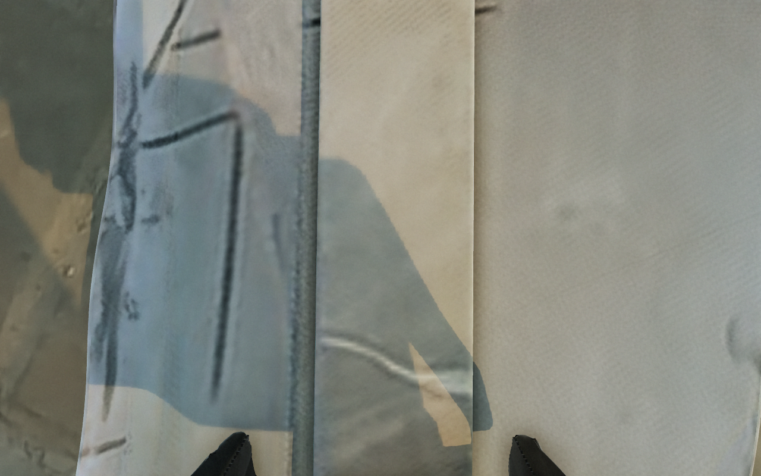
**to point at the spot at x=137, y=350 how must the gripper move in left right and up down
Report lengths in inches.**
left 2.9 inches / up 0.4 inches

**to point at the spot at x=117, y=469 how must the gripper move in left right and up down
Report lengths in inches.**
left 3.2 inches / down 0.9 inches

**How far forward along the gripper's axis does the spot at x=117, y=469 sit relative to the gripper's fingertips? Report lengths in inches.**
approx. 0.4 inches

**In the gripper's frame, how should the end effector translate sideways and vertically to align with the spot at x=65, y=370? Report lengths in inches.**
left 6.4 inches / down 2.0 inches

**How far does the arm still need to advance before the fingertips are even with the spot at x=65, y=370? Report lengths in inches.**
approx. 3.1 inches

